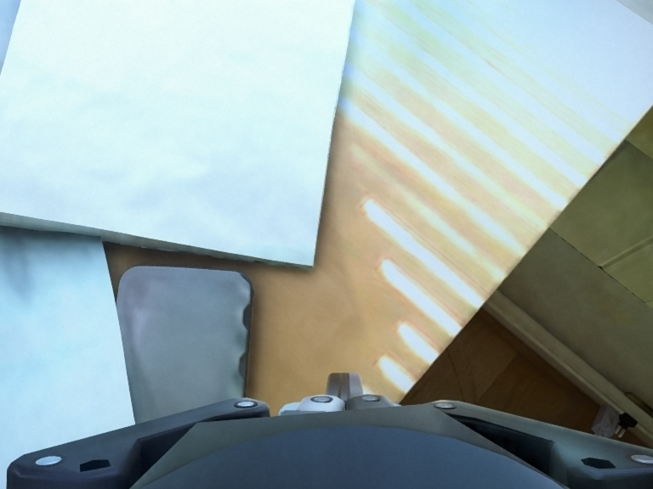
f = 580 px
Where's the point at x=644, y=97 relative to the claw, left or right? Format: JSON
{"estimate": "right"}
Between the point at x=454, y=272 and the point at x=326, y=20, which lies closer to the gripper fingers? Format: JSON
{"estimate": "point at x=454, y=272"}
How far should the fingers shift up or down, in the wrist frame, to be in line with the point at x=644, y=97? Answer in millimeters. Format: JSON Positive means up.
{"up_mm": 131}
How far does the hand need to go straight ahead to be even with the point at x=644, y=97? Answer in millimeters. Format: JSON
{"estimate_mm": 116}
